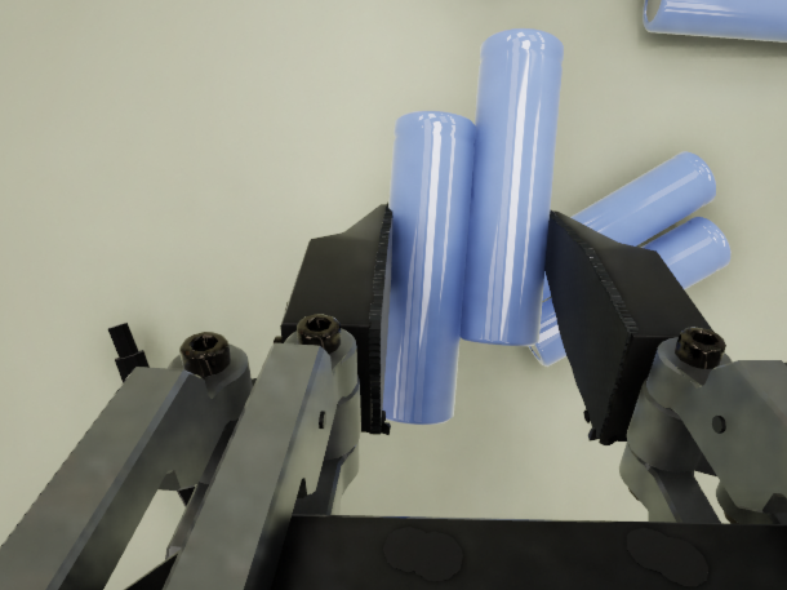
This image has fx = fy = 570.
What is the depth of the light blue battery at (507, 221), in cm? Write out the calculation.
Physical span ~ 6.4 cm
Endpoints: (497, 344), (523, 28)
Span in pixels = sqrt((523 - 497)**2 + (344 - 28)**2) = 317 px
Distance = focal length * physical span / span in pixels = 570 * 6.4 / 317 = 11.5 cm
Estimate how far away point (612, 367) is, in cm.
8.3
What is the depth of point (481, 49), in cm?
12.3
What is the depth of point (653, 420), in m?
0.07
